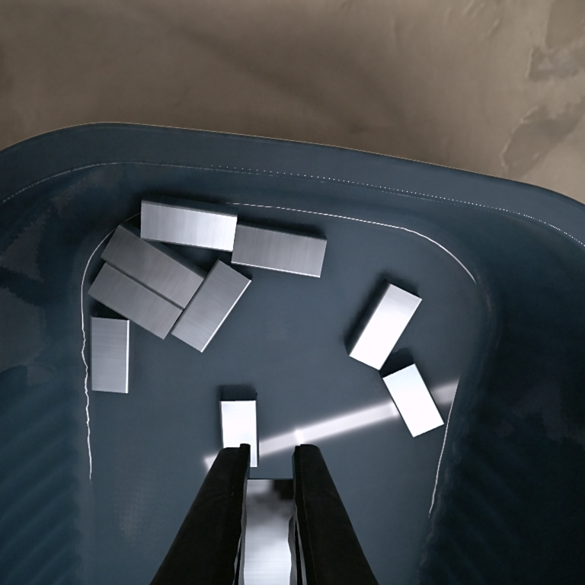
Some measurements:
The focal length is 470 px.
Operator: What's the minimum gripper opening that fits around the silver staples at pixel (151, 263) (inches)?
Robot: The silver staples at pixel (151, 263): about 0.5in.
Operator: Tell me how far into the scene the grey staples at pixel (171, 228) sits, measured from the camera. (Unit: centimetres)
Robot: It's roughly 14.0cm from the lens.
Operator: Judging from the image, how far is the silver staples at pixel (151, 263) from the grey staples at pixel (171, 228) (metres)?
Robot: Roughly 0.013m in a straight line.
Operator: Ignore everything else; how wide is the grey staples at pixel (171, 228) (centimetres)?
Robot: I'd put it at 1.4cm.
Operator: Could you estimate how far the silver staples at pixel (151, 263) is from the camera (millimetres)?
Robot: 145mm, roughly.
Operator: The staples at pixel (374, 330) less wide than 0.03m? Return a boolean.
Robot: True
